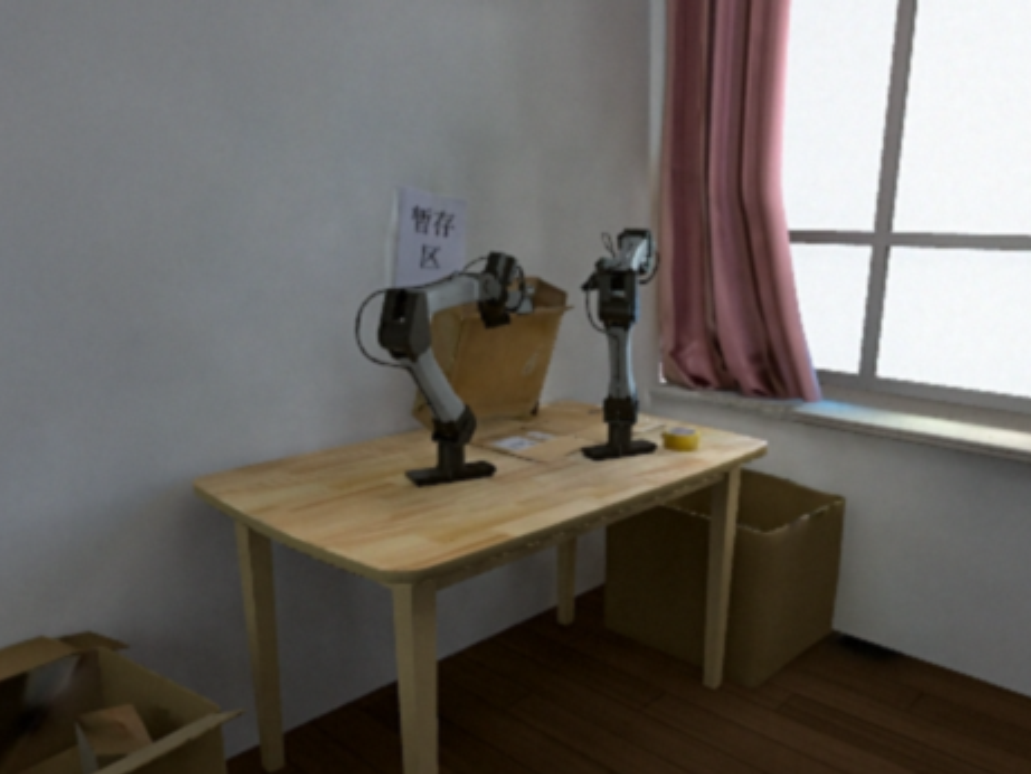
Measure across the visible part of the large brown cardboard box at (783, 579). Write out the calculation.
Actual size ≈ 63.6 cm
Opposite edges: (775, 673), (793, 481)
Size in the image = √((793 − 775)² + (673 − 481)²) = 193 px
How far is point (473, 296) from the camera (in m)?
1.826
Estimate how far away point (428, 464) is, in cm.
201.8
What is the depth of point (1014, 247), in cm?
270.1
